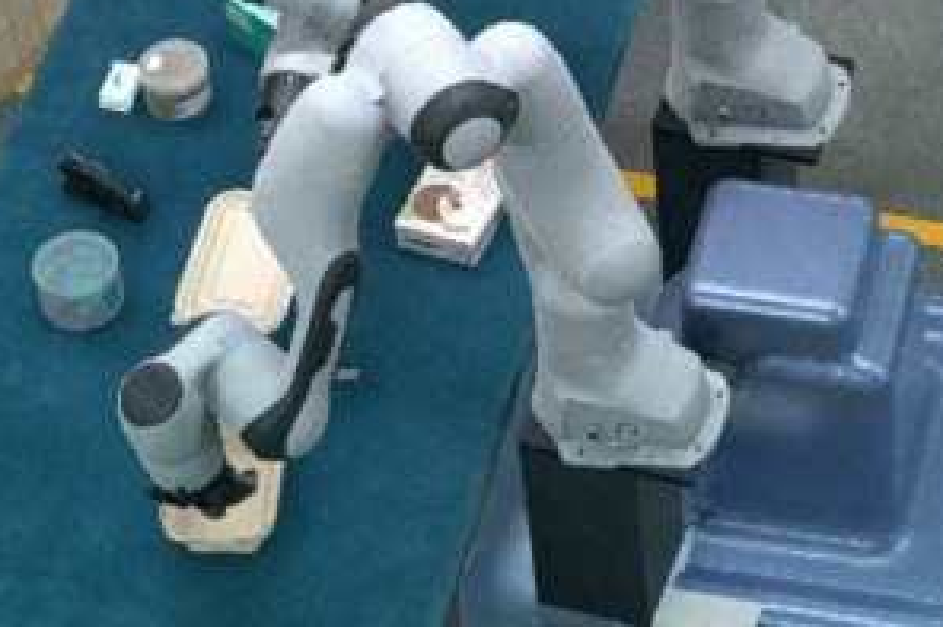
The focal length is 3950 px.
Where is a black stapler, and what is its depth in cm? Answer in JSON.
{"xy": [122, 195], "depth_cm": 472.2}
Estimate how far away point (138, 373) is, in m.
4.072
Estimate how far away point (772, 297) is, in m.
4.561
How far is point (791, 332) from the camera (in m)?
4.563
